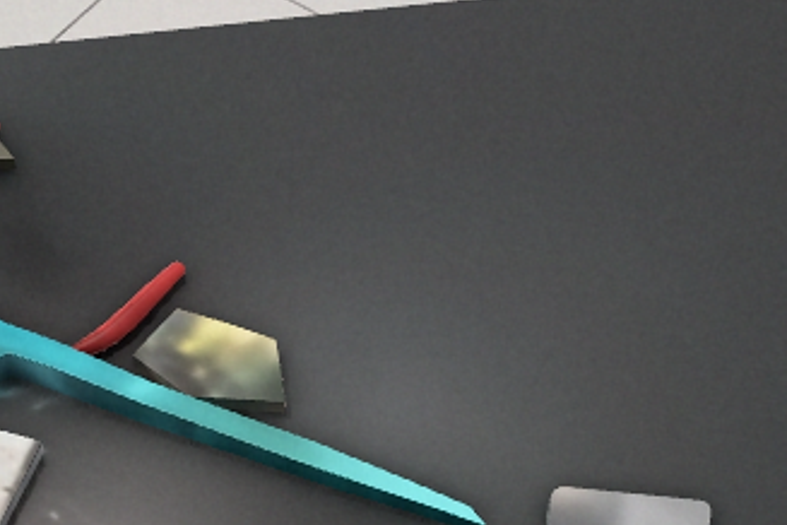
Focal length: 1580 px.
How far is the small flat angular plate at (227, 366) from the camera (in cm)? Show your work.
True size ≈ 6.5 cm
Edge pixels: (146, 339), (283, 385)
Apparent size = √((283 - 146)² + (385 - 339)²) = 145 px
Distance from the camera = focal length × true size / apparent size = 1580 × 6.5 / 145 = 70.8 cm
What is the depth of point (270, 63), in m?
0.816
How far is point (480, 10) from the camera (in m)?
0.835
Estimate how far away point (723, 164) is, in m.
0.773
